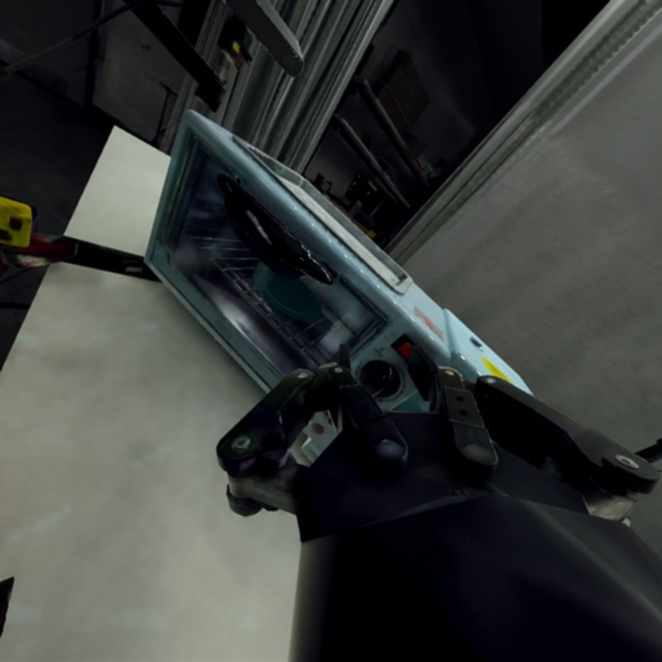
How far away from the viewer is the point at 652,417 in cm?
66.7

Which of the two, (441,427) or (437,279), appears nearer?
(441,427)

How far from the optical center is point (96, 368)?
0.20 m

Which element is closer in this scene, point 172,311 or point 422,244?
point 172,311

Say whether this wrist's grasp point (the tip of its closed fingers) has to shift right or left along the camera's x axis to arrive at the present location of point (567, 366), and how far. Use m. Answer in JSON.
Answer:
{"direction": "right", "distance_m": 0.788}

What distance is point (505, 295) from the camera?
952 mm

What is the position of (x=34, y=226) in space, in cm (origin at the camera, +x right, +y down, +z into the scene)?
(-33.3, -11.8, 25.9)

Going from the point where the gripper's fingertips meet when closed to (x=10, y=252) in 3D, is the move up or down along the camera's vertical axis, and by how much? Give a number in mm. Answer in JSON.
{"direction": "up", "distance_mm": 85}

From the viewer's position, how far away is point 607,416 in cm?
72.4

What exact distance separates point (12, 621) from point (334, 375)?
0.20 metres

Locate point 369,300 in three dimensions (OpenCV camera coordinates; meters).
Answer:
(0.031, -0.025, 0.187)

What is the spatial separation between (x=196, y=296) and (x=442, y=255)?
1.19m

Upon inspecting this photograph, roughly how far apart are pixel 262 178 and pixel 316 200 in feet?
0.53

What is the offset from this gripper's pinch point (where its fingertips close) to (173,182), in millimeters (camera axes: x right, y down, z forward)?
(-192, -167, 59)

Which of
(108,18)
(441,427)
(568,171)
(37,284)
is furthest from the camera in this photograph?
(37,284)

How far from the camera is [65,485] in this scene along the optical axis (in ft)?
0.50

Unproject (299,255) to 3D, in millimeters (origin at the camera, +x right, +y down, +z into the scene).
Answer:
(-24, -57, 175)

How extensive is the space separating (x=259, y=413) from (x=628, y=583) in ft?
0.29

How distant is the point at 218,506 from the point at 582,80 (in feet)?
5.53

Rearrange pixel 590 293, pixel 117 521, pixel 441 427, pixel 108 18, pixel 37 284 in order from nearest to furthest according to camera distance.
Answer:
pixel 441 427, pixel 117 521, pixel 108 18, pixel 590 293, pixel 37 284

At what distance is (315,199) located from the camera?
33.7 cm

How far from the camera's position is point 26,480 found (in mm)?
144

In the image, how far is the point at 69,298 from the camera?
230 millimetres

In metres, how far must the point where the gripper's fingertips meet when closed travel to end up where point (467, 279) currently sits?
1.10

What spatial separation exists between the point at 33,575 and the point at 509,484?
238 millimetres

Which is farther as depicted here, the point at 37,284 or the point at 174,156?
the point at 37,284

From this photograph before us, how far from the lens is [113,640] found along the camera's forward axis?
4.99 inches
